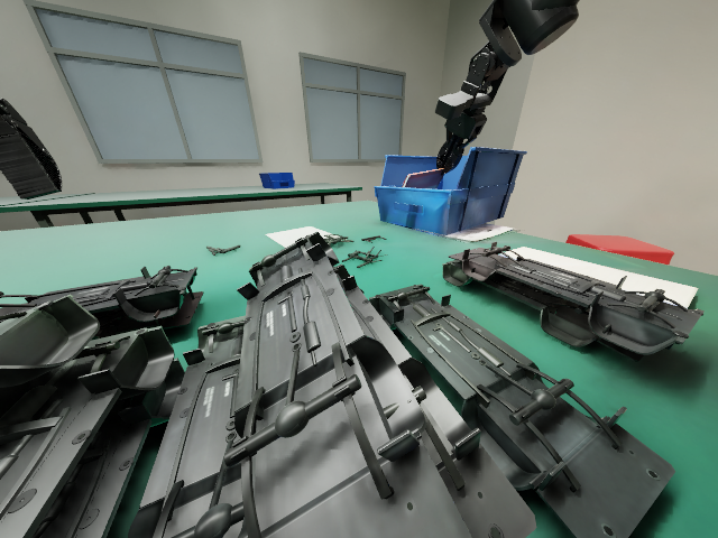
### depth from camera for the spot at pixel column 592, row 433
approx. 120 mm

### depth from camera for the spot at pixel column 173, row 489
approx. 96 mm

### depth from camera for the toy car chassis at column 623, row 308
approx. 178 mm

### depth from camera for the blue bin at column 469, row 203
approx. 539 mm

### depth from camera for the spot at pixel column 172, row 478
approx. 100 mm

### depth from camera for the spot at pixel column 89, row 339
approx. 109 mm

